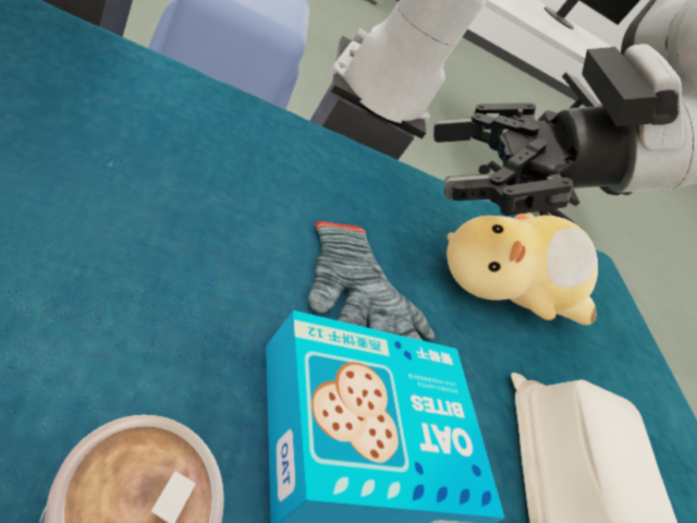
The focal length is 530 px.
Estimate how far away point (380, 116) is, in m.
0.854
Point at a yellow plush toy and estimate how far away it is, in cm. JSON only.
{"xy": [498, 259], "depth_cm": 58.0}
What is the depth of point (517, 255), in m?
0.572
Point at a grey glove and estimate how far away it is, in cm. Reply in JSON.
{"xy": [337, 271], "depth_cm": 53.9}
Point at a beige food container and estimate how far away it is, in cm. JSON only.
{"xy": [533, 511], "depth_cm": 45.4}
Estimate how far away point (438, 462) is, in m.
0.386
